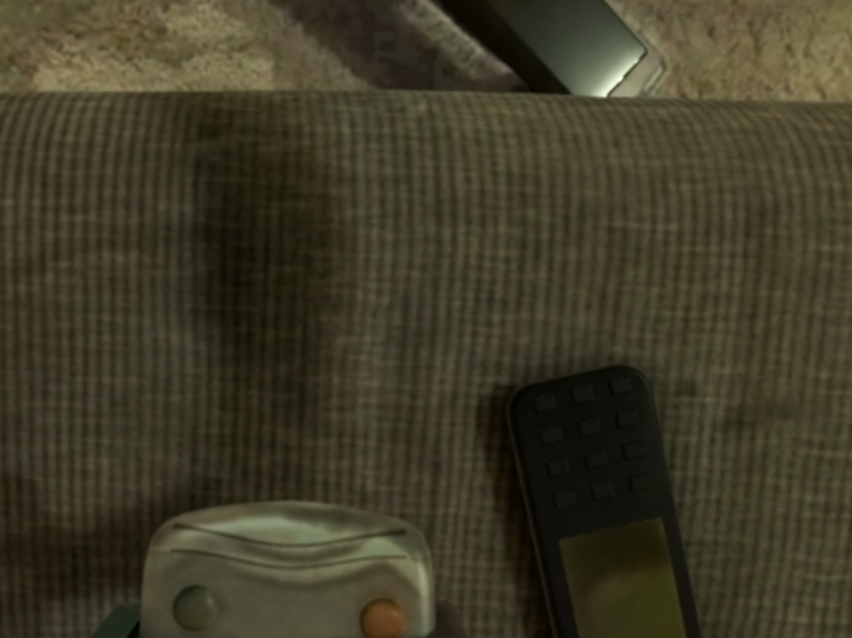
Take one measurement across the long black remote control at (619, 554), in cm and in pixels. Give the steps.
Physical size ≈ 5.3 cm
Opposite edges: (540, 571), (683, 541)
Size in pixels = √((683 − 540)² + (571 − 541)²) = 146 px
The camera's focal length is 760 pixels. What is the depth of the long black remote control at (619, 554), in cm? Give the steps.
Depth = focal length × physical size / size in pixels = 760 × 5.3 / 146 = 27.6 cm
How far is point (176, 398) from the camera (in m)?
0.29
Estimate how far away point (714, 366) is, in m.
0.29
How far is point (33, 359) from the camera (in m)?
0.29
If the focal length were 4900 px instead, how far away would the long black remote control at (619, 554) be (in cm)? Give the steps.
Depth = focal length × physical size / size in pixels = 4900 × 5.3 / 146 = 177.9 cm
